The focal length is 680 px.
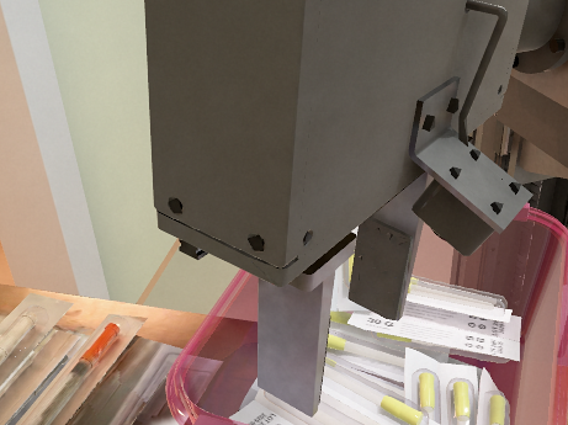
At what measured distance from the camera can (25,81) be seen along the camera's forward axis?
1.230 metres

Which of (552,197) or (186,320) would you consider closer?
(186,320)

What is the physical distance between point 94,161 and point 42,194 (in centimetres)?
19.3

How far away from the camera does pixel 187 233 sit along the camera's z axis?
180mm

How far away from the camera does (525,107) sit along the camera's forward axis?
25.16 inches

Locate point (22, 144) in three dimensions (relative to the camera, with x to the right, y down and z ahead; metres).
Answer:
(-0.499, -0.129, 1.298)

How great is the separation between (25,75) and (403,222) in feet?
3.647

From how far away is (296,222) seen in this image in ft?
0.531

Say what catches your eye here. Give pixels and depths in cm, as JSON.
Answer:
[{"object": "syringe packet", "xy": [15, 330], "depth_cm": 33.6}, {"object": "needle packet", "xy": [489, 397], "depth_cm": 30.7}]

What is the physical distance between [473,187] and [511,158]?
0.635m

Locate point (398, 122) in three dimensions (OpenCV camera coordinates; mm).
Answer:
(32, -25, 193)

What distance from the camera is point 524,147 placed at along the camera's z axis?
30.91 inches

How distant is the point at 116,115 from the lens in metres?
1.605

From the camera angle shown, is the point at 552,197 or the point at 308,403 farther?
the point at 552,197

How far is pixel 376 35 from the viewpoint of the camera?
162 millimetres

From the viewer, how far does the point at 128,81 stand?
5.424 ft

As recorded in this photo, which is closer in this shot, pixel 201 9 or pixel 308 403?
pixel 201 9
